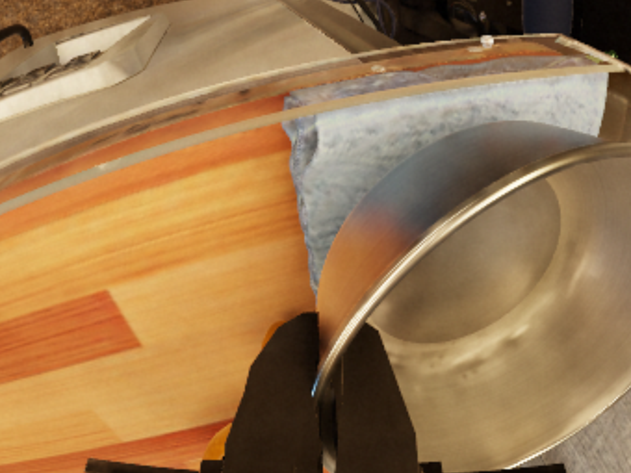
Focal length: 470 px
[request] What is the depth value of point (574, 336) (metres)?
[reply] 0.143m
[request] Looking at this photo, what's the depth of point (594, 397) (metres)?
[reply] 0.131m
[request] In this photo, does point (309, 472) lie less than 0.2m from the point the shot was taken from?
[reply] yep
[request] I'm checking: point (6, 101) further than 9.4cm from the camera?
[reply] yep
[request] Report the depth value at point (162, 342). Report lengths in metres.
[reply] 0.162m
